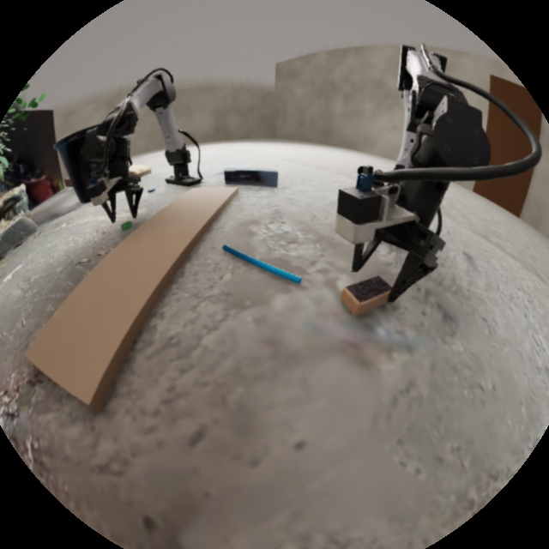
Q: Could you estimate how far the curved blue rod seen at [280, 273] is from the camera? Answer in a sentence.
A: From the viewpoint of this photo, the curved blue rod seen at [280, 273] is 315 mm away.
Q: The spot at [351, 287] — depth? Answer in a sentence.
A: The image puts the spot at [351, 287] at a depth of 271 mm.
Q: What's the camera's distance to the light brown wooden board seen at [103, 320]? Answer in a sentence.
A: The light brown wooden board seen at [103, 320] sits 205 mm from the camera.
